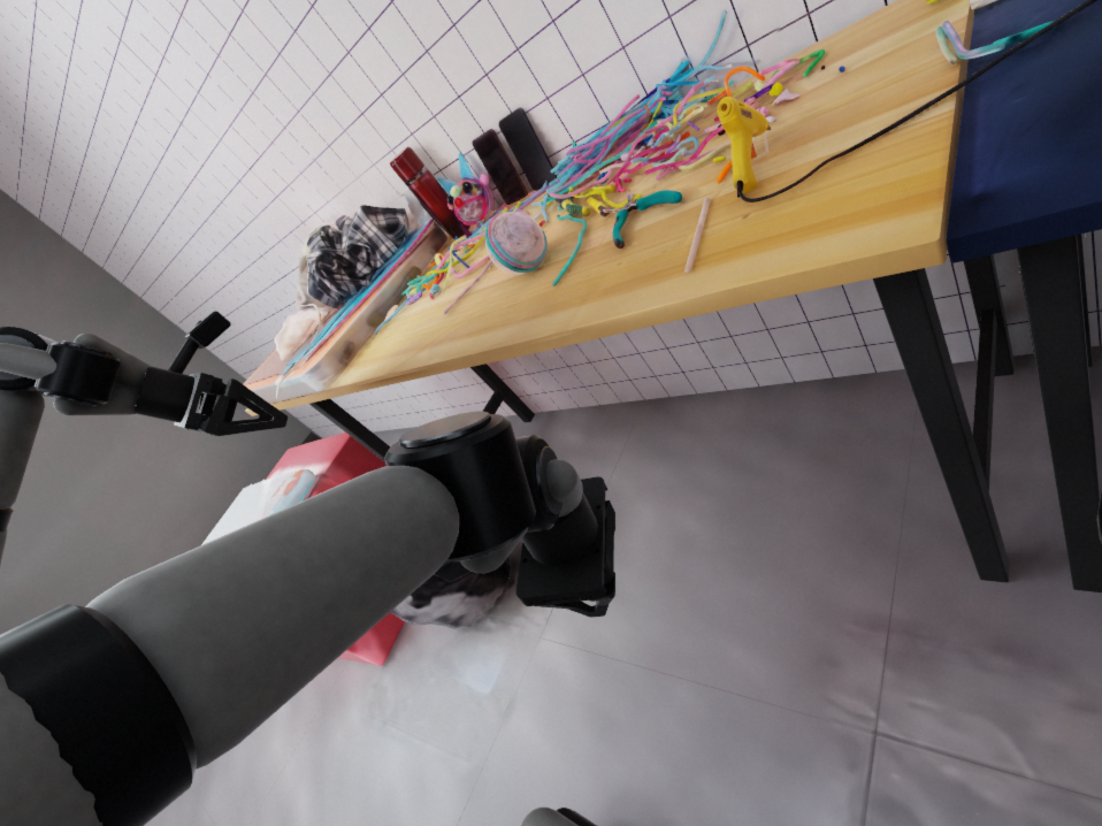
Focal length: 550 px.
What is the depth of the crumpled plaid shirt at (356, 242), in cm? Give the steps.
Actual span: about 31.4 cm
Edge pixels: (307, 292), (391, 208)
Apparent span = sqrt((391 - 307)^2 + (292 - 208)^2) = 119 px
Distance from the camera = focal length * actual span / apparent span = 550 * 31.4 / 119 = 145.1 cm
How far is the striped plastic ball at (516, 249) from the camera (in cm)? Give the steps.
Actual span: about 9.9 cm
Edge pixels: (516, 211), (516, 273)
Apparent span = 273 - 211 = 62 px
Distance from the camera = focal length * actual span / apparent span = 550 * 9.9 / 62 = 87.8 cm
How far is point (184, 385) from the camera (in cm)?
63.8
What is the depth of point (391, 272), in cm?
140.6
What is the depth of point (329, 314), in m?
1.52
